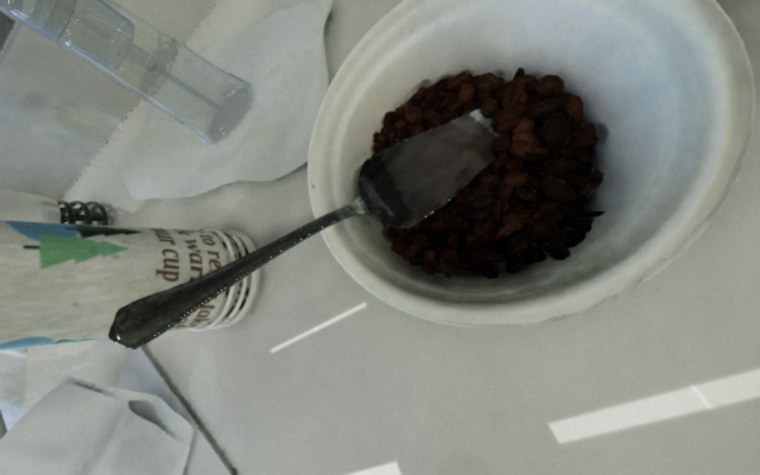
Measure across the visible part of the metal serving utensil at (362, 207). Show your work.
Actual size ≈ 20.0 cm
Edge pixels: (120, 344), (498, 131)
Apparent size = √((498 − 120)² + (344 − 131)²) = 434 px
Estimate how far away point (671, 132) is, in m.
0.074
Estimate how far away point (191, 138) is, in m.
0.263
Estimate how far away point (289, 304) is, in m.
0.187
